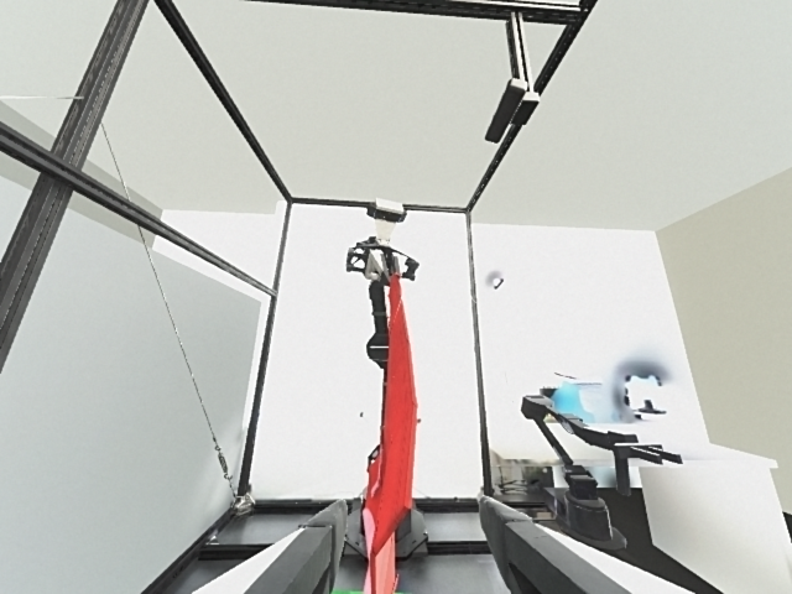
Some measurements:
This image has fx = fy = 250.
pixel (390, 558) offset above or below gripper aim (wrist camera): Down by 7.1 inches.
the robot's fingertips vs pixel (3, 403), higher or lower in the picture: Lower.
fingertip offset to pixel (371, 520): Left by 2.0 inches, then down by 11.1 inches, then forward by 13.4 inches.
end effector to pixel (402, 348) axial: 6.7 inches.
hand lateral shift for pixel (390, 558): Left by 0.6 inches.
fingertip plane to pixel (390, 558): 6.5 inches.
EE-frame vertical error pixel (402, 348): Up by 1.9 inches.
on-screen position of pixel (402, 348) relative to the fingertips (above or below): Above.
